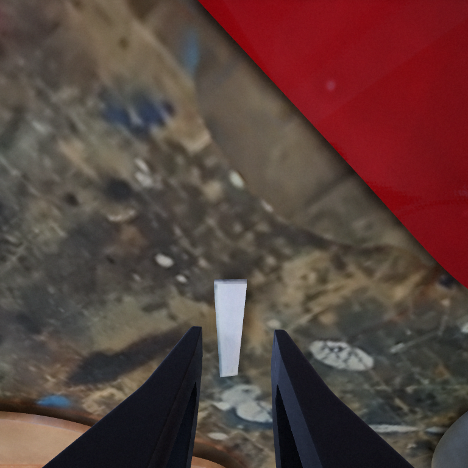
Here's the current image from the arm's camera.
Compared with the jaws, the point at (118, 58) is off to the left.
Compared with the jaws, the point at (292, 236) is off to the right.
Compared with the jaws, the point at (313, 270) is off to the right.
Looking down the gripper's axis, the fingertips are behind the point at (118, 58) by 0.8 cm.
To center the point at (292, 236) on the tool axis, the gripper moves 1.4 cm right and 3.2 cm up.
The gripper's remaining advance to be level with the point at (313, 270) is 0.8 cm.
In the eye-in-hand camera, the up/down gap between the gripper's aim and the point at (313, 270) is 2.1 cm up.
